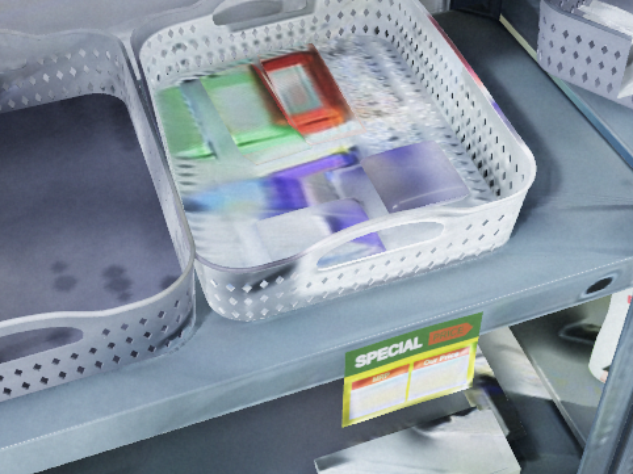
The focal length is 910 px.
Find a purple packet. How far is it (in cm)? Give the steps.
Location: (413, 180)
Opposite edges: (374, 187), (454, 167)
Size in pixels = √((454 - 374)² + (187 - 167)²) = 82 px
True size ≈ 6.7 cm
Depth = focal length × true size / size in pixels = 910 × 6.7 / 82 = 74.4 cm
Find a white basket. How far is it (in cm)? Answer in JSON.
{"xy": [218, 205], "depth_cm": 74.4}
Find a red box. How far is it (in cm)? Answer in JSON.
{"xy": [321, 97], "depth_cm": 83.5}
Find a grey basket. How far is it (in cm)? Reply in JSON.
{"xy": [41, 244], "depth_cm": 71.8}
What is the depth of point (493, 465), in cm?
95.7
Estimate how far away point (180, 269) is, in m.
0.69
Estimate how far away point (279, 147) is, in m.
0.78
